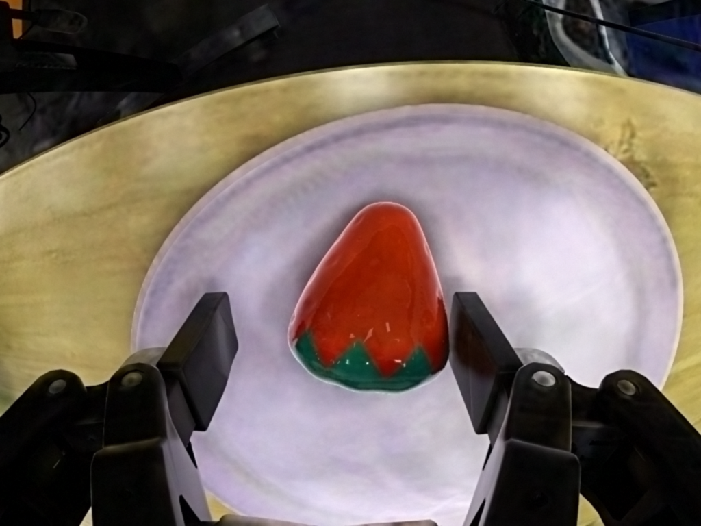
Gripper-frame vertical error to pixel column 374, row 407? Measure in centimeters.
Move 5.7 cm down.

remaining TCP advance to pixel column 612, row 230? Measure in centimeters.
Approximately 0.8 cm.

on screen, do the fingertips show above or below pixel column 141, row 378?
In the photo, the fingertips are above pixel column 141, row 378.

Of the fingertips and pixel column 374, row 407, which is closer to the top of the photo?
The fingertips are nearer the top of the photo than pixel column 374, row 407.

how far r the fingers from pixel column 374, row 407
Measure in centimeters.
Something like 5.9 cm.

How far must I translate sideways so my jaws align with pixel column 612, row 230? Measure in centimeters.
Should be 10.2 cm to the right.

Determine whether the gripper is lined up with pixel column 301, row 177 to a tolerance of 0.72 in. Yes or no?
no

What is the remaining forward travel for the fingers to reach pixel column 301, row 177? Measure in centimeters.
Pixel column 301, row 177 is 0.8 cm ahead.

